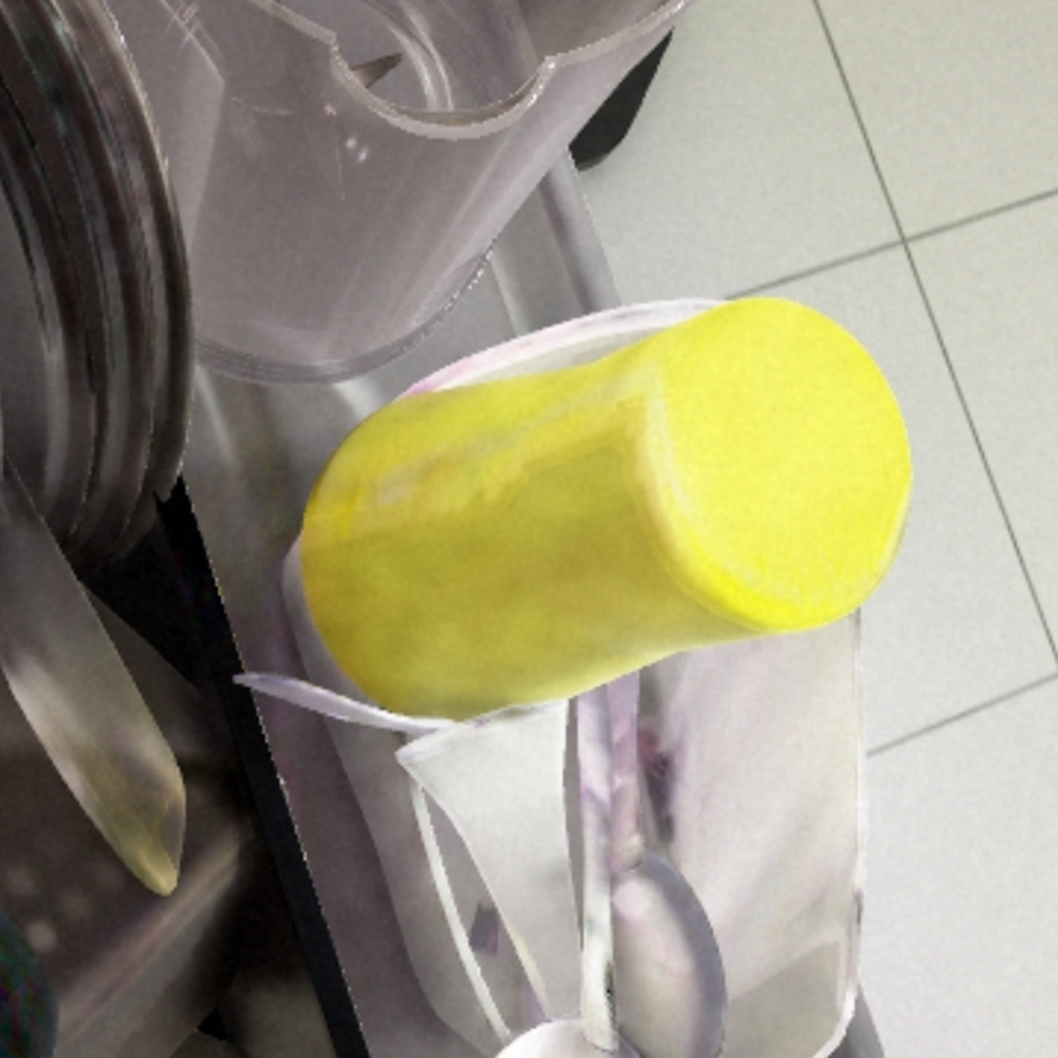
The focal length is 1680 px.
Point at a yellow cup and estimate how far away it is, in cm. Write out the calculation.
Pixel: (508, 514)
Edges: (564, 368), (648, 664)
Size in pixels = √((648 − 564)² + (664 − 368)²) = 308 px
Real size ≈ 5.9 cm
Depth = focal length × real size / size in pixels = 1680 × 5.9 / 308 = 32.2 cm
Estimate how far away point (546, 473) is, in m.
0.31
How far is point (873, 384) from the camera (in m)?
0.30
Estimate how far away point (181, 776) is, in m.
0.38
